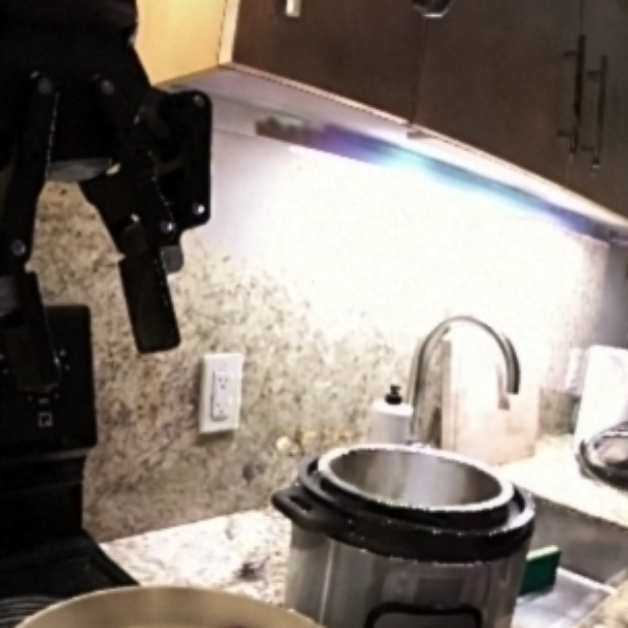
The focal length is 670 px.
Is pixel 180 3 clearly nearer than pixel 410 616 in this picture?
No

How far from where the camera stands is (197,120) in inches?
10.36

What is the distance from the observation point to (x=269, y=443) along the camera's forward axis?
3.493 ft

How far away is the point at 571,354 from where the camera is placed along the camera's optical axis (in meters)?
1.85

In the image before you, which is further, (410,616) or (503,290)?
(503,290)

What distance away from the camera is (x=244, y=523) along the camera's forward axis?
3.234 ft

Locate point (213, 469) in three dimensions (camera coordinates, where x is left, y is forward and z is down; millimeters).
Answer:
(154, 990, 236)

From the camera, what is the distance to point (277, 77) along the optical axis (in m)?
0.61

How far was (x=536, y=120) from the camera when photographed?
0.94 meters

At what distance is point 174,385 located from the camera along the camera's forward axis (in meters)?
0.92

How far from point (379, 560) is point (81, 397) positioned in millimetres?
372

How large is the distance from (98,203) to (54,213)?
22.50 inches

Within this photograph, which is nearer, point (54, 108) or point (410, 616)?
point (54, 108)

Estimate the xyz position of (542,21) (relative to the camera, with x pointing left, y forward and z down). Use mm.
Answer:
(-343, 928, -462)

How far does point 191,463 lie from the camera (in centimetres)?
95.8

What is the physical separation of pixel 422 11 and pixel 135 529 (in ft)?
2.85

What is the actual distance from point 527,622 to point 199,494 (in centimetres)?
58.9
